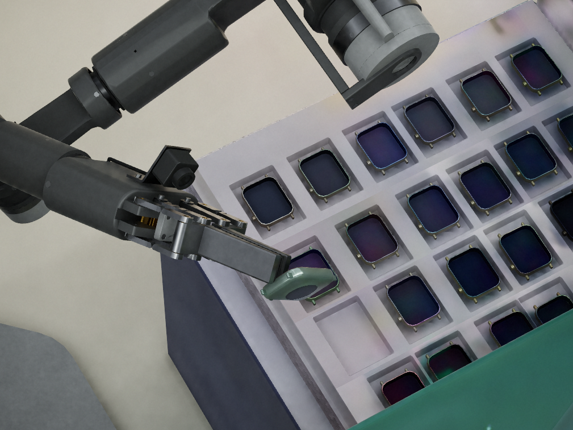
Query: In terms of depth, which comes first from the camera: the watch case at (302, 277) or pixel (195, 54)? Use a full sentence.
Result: In the depth comparison of the watch case at (302, 277) and pixel (195, 54), the closer one is the watch case at (302, 277).
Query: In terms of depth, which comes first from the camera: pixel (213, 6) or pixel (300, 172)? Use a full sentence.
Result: In the depth comparison of pixel (213, 6) and pixel (300, 172), the closer one is pixel (213, 6).
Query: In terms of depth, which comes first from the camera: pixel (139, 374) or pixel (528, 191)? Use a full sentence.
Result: In the depth comparison of pixel (139, 374) and pixel (528, 191), the closer one is pixel (528, 191).
